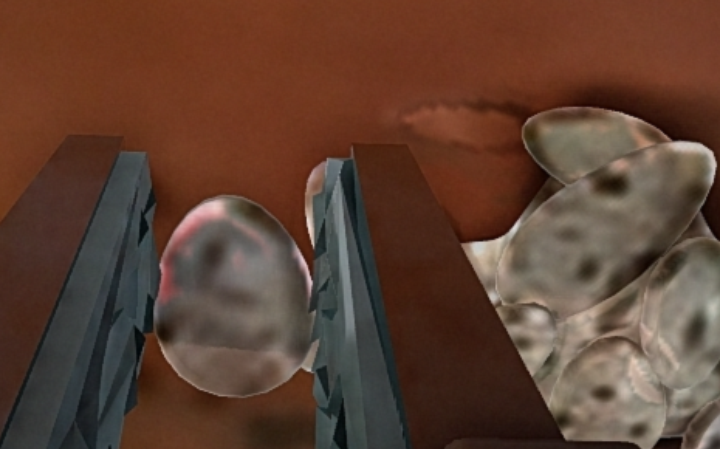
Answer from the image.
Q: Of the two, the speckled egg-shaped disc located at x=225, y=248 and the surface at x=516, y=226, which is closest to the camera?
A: Weighing the speckled egg-shaped disc located at x=225, y=248 against the surface at x=516, y=226 for camera distance, the nearer is the speckled egg-shaped disc located at x=225, y=248.
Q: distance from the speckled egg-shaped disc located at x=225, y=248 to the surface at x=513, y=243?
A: In the real scene, the speckled egg-shaped disc located at x=225, y=248 and the surface at x=513, y=243 are separated by 4.2 centimetres, point to point.
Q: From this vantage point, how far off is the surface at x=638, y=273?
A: The scene depth at the surface at x=638, y=273 is 10.3 centimetres.
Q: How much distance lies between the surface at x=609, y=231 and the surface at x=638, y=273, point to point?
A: The direct distance between the surface at x=609, y=231 and the surface at x=638, y=273 works out to 0.6 centimetres.
